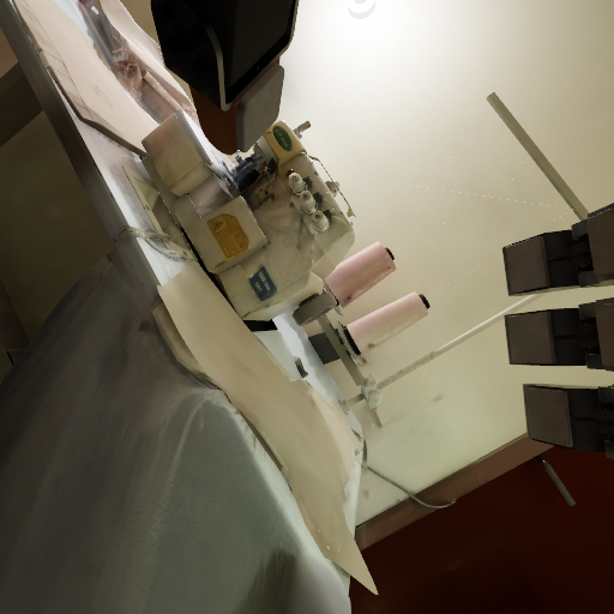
| larger camera distance the point at (335, 449) or the plain beige fabric panel seen at (210, 326) | The point at (335, 449). |
| larger camera distance the point at (210, 366) or the point at (426, 533) | The point at (426, 533). |
| larger camera distance the point at (417, 549) or the point at (539, 260) | The point at (417, 549). |
| the point at (307, 452) distance from the point at (217, 380) | 0.139 m. |
| the point at (217, 380) camera range | 0.342 m. |
| depth of the point at (307, 452) | 0.392 m. |
| d(the point at (426, 533), the plain beige fabric panel seen at (210, 326)) | 0.932 m. |
| the point at (335, 449)–the point at (417, 549) distance | 0.702 m. |
